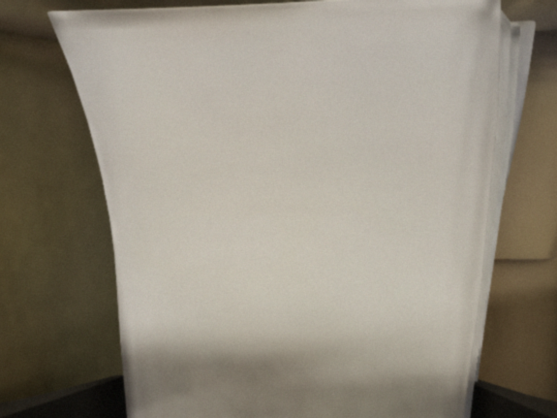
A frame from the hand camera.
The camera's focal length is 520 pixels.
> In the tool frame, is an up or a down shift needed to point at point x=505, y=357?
Go down.
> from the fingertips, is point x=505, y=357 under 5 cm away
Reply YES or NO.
NO
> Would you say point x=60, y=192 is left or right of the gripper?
Left, I think.
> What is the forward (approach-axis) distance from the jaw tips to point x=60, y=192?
1.3 cm in the pointing direction.
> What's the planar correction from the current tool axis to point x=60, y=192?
Go 6.3 cm left and 5.4 cm up.
